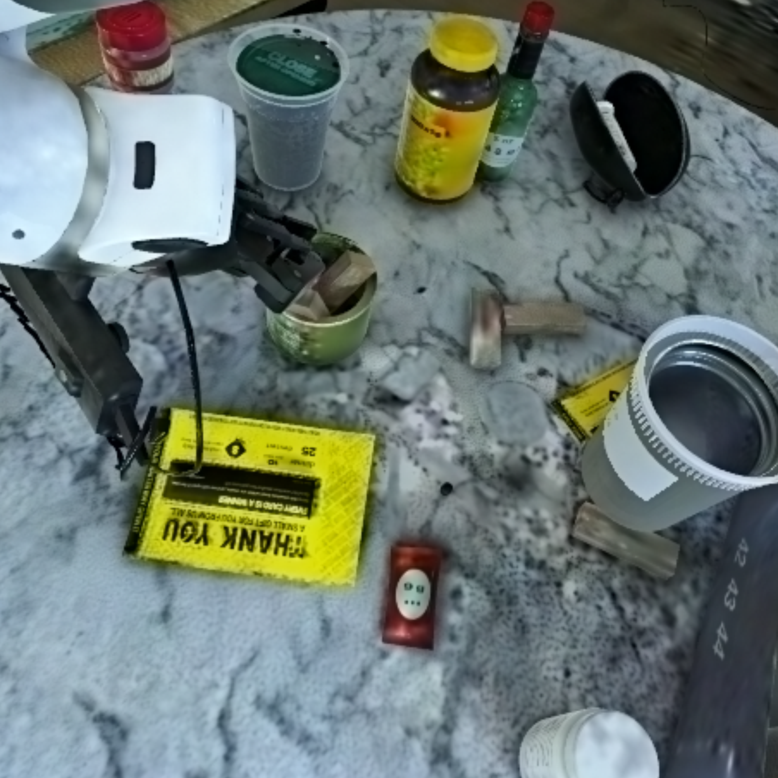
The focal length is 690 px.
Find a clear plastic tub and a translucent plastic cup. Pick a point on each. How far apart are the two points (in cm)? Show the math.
Clear plastic tub: pixel (635, 486), depth: about 45.7 cm
Translucent plastic cup: pixel (279, 123), depth: about 57.5 cm
Difference in the image plane: about 38.1 cm
Depth difference = 57.5 - 45.7 = 11.8 cm
Distance = sqrt(difference in the image plane^2 + depth difference^2) = sqrt(38.1^2 + 11.8^2) = 39.9 cm
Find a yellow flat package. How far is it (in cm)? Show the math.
Location: (210, 522)
Edges: (142, 482), (364, 511)
Size in pixels = sqrt((364 - 142)^2 + (511 - 482)^2) = 224 px
True size: about 15.3 cm
Depth = focal length * true size / size in pixels = 690 * 15.3 / 224 = 47.1 cm
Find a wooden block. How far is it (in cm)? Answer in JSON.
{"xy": [486, 329], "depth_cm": 58.8}
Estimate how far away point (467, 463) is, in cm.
53.4
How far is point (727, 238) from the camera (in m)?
0.724
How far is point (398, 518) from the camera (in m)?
0.501
